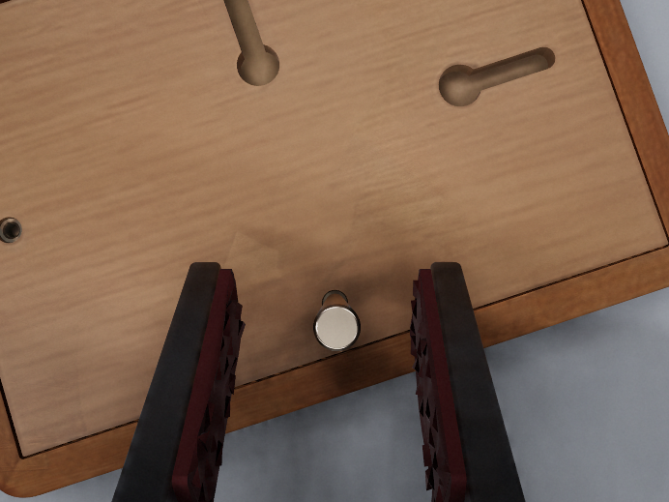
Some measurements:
- Compute the depth of the spot at column 552, row 465 in camera coordinates.
- 5.9 inches
- Tell me the distance from the viewpoint to the spot at column 348, row 459.
- 5.9 inches
- Say how much deeper the spot at column 342, row 380 sits than the spot at column 188, row 287.
- 1.3 inches
